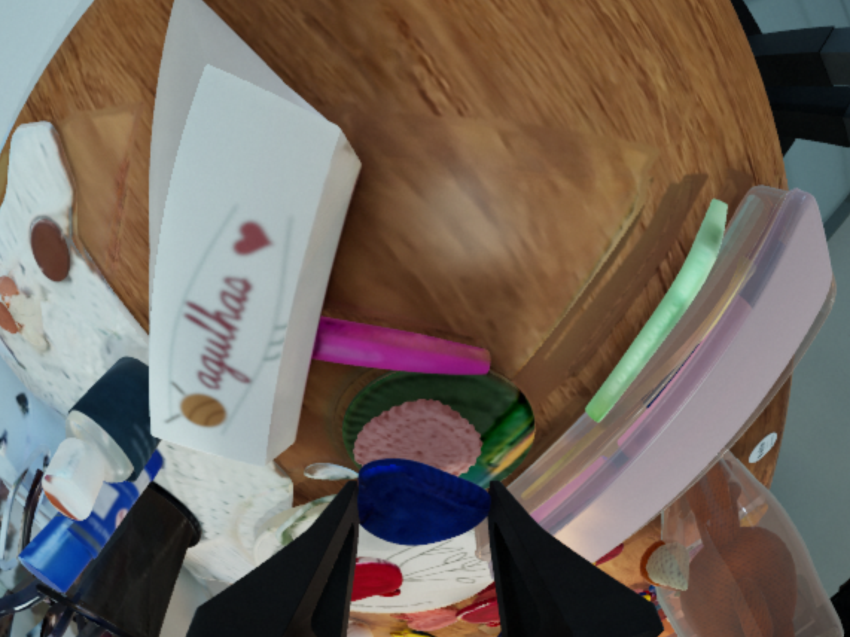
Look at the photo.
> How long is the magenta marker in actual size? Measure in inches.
2.3
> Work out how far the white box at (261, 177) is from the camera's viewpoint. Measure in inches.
3.3
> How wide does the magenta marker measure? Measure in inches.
0.5
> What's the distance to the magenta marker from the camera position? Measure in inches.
4.8
